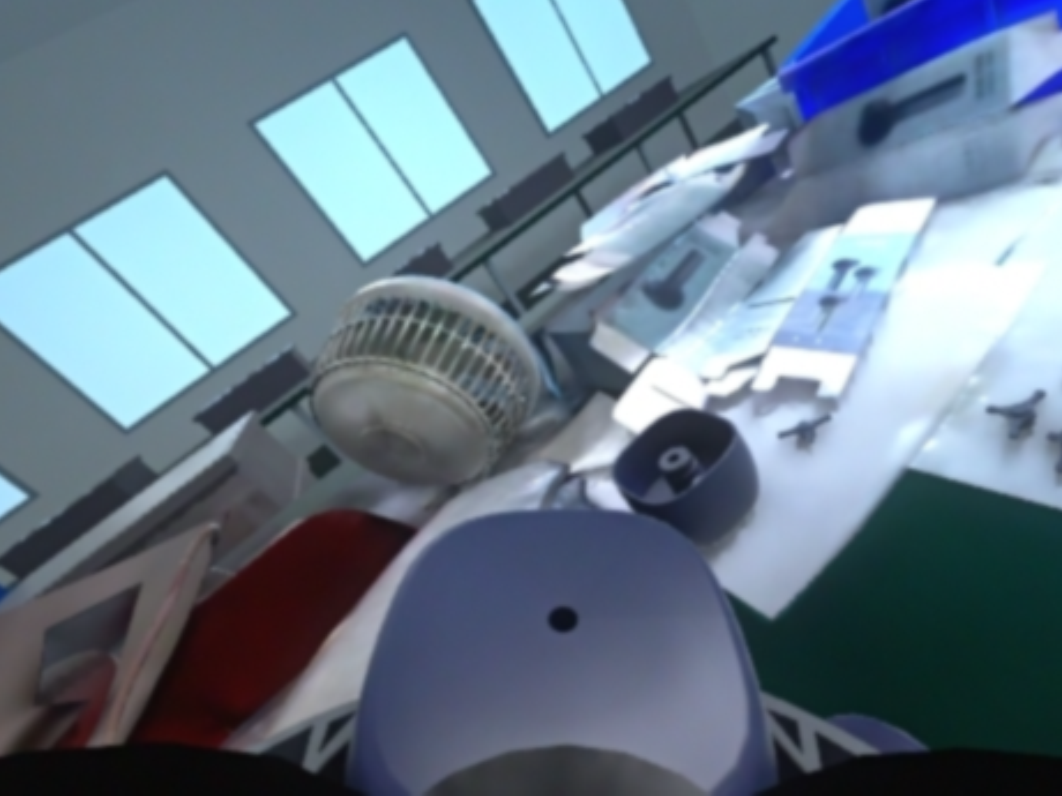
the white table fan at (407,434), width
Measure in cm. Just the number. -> 23.1
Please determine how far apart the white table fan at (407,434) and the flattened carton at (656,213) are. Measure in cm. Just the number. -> 38.8
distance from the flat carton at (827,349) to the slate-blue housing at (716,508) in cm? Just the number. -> 18.2
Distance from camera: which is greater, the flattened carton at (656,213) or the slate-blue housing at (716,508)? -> flattened carton
